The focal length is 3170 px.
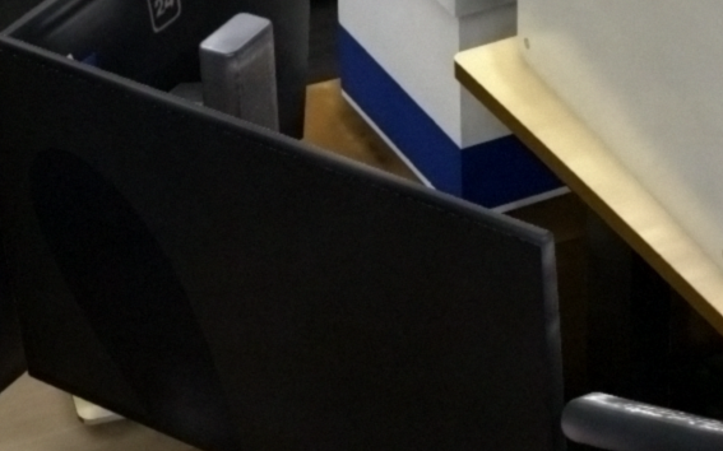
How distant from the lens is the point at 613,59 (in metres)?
2.518

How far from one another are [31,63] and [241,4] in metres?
0.399

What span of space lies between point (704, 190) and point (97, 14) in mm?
517

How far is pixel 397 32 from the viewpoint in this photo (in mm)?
3183

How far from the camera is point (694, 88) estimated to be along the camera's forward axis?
2.390m

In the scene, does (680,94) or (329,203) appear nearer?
(329,203)

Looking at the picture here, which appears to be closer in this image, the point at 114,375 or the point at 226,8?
the point at 114,375

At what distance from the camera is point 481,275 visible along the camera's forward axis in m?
2.200

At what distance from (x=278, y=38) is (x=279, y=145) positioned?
1.932ft

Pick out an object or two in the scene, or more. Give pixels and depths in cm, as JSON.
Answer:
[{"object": "desk monitor", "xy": [301, 272], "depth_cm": 231.5}]

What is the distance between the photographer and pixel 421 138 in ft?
10.500

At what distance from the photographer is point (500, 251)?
2175mm

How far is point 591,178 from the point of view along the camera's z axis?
2543 millimetres

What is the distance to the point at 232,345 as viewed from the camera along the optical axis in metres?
2.413

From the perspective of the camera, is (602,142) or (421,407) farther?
(602,142)

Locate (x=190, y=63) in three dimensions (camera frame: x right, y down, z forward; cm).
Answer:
(-14.5, -13.8, 269.1)

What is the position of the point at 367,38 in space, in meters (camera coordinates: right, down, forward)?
(0.007, -0.192, 3.262)

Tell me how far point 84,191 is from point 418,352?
0.310m
